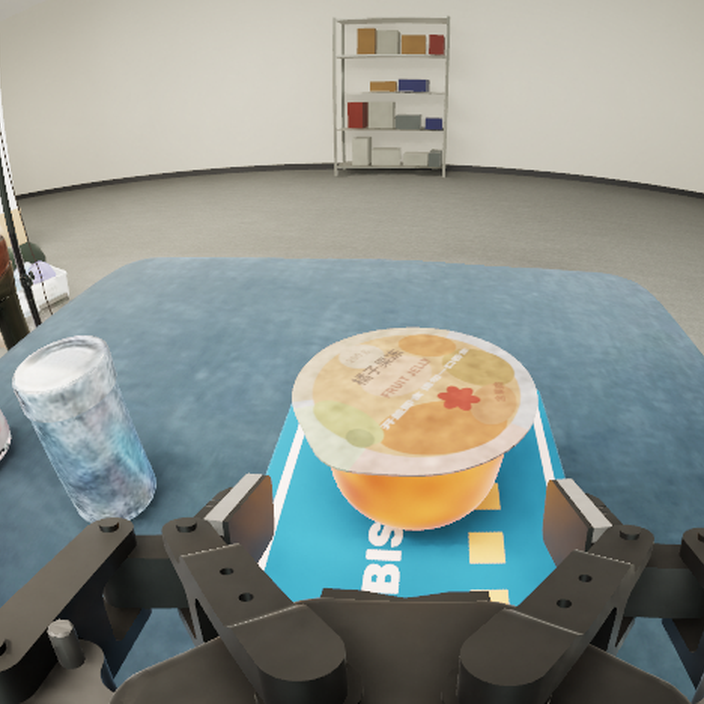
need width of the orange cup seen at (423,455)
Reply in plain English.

Best guess: 8.5 cm.

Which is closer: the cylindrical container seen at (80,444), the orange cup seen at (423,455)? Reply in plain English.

That's the orange cup.

